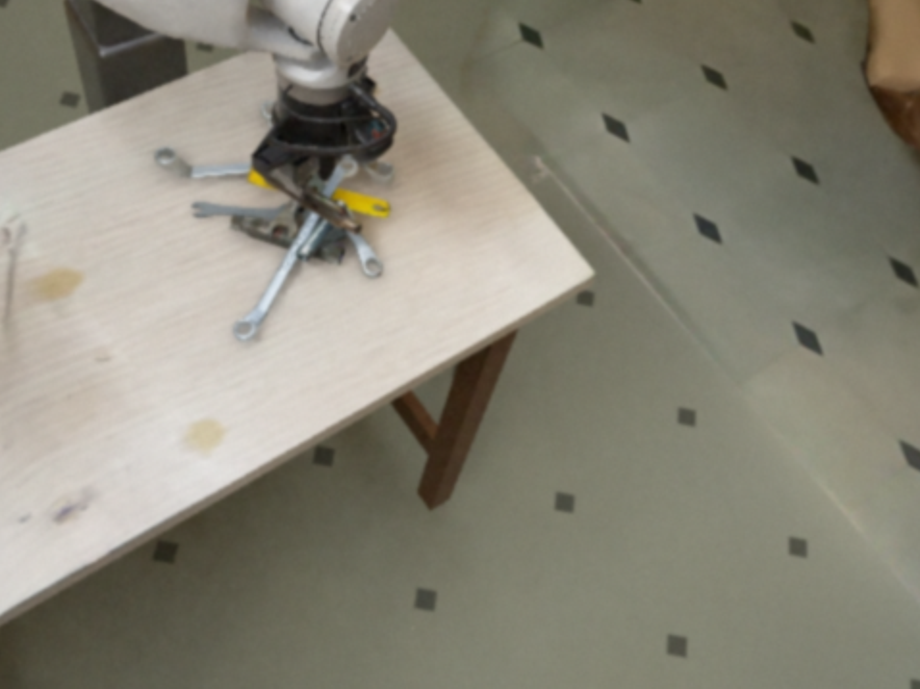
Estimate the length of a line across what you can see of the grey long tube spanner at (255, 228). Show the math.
Actual span ≈ 6.7 cm
Edge pixels: (231, 220), (292, 240)
Apparent span = √((292 − 231)² + (240 − 220)²) = 64 px
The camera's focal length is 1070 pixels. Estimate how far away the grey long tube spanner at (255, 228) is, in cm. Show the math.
Distance from the camera = focal length × actual span ÷ apparent span = 1070 × 6.7 ÷ 64 = 112.0 cm
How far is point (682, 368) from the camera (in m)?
1.990
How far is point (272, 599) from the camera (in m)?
1.672
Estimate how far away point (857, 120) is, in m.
2.365
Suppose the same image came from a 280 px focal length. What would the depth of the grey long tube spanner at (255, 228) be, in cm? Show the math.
Distance from the camera = focal length × actual span ÷ apparent span = 280 × 6.7 ÷ 64 = 29.3 cm
